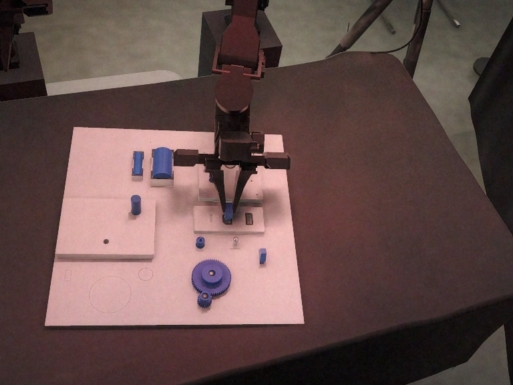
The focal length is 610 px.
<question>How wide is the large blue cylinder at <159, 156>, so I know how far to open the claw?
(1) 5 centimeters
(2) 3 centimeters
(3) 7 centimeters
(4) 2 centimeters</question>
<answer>2</answer>
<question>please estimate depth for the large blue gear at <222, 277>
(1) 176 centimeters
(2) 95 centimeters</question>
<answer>2</answer>
